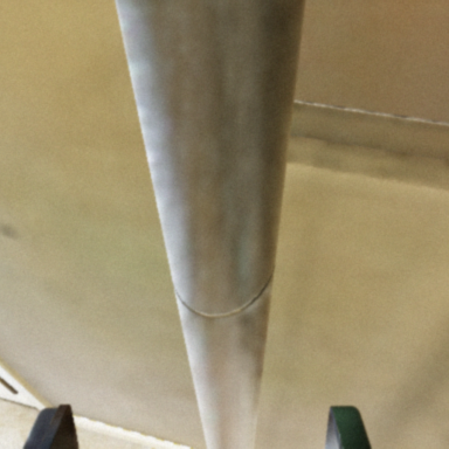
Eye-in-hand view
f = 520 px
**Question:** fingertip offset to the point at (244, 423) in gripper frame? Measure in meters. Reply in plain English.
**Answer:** 0.011 m right, 0.012 m down and 0.010 m forward from the fingertips.

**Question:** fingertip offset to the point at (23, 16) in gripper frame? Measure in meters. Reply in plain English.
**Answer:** 0.109 m left, 0.083 m up and 0.219 m forward from the fingertips.

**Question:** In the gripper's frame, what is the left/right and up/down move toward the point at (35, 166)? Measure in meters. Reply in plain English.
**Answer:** The sideways and vertical offset from the gripper's axis to the point at (35, 166) is 0.148 m left and 0.032 m down.

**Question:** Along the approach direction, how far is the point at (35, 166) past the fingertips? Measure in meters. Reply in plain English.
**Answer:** It's 0.302 m.

